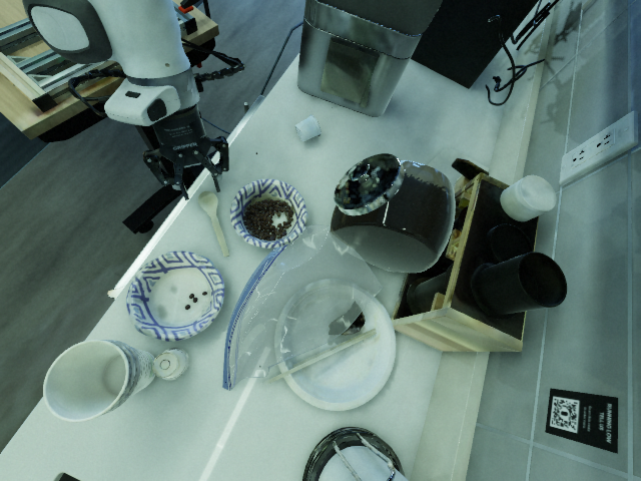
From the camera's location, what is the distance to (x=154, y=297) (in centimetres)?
52.2

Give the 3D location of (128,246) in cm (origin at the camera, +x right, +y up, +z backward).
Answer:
(-89.9, -2.6, -136.8)

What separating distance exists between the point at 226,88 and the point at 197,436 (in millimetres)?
1850

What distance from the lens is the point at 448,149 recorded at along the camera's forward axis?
761mm

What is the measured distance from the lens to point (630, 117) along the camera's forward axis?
43.0 centimetres

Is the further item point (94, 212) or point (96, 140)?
point (96, 140)

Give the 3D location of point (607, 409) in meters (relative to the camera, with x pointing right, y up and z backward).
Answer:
(0.292, -0.171, -0.297)

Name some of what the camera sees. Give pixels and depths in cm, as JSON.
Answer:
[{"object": "paper bowl", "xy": [154, 306], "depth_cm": 51.7}, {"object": "clear zip bag", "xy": [267, 313], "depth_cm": 47.9}, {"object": "stacked cup", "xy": [94, 378], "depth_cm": 41.7}, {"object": "small white jar", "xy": [536, 193], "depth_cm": 44.5}, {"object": "pale spoon", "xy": [206, 203], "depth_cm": 59.9}]

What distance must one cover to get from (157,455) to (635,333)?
0.640 m

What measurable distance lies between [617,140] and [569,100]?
0.799 feet

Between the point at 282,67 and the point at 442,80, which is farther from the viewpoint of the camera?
the point at 282,67

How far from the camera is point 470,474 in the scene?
0.415m

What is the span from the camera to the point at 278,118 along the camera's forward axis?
2.326ft

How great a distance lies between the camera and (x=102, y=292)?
4.208 ft

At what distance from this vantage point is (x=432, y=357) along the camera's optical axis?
574 mm

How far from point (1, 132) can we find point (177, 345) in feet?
5.856

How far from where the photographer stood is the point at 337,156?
2.298ft

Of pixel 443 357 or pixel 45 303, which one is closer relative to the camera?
pixel 443 357
